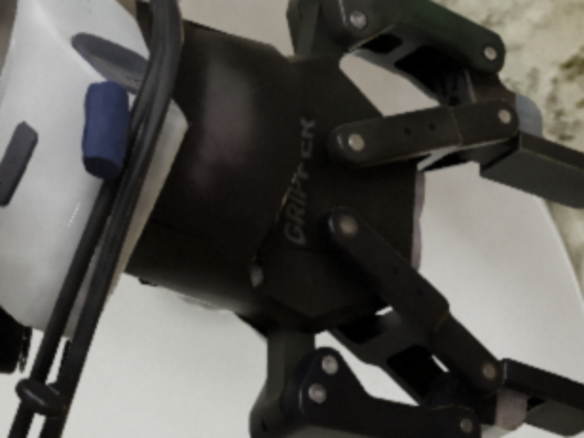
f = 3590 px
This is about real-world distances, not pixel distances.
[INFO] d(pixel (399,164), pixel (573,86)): 16.4 centimeters
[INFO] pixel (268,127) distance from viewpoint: 93.9 centimeters
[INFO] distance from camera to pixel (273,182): 93.8 centimeters
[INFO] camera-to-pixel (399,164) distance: 99.1 centimeters
